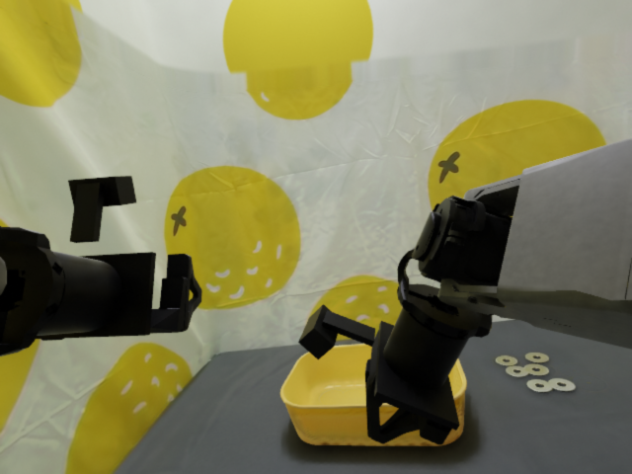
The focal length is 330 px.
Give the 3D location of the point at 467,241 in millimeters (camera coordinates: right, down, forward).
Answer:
(104, 3, 224)

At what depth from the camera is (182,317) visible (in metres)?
0.274

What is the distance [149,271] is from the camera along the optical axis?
261 mm

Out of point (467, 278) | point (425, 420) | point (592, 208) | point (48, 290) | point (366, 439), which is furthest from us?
point (366, 439)

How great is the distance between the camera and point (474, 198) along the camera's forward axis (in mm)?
252

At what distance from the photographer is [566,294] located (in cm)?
15.7

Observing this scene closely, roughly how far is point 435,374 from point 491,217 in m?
0.132

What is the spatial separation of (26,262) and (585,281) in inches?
12.14

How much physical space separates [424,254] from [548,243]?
84 mm

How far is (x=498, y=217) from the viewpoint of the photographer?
0.240 meters

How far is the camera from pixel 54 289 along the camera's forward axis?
0.197 meters

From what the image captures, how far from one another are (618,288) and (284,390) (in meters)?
0.420

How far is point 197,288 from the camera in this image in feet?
1.119

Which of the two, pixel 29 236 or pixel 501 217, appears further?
pixel 501 217

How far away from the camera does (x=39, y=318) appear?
193 mm

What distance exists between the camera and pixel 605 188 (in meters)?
0.161

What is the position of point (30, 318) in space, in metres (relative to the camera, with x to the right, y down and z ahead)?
(-0.169, 0.048, 0.192)

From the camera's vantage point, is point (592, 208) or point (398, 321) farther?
point (398, 321)

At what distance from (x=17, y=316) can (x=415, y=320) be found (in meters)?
0.266

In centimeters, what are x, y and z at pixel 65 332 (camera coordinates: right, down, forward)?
(-17.6, 6.7, 22.9)

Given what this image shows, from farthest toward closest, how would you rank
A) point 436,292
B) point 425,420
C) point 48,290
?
1. point 436,292
2. point 425,420
3. point 48,290

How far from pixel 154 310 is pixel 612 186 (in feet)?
1.040

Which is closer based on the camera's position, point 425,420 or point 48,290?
point 48,290
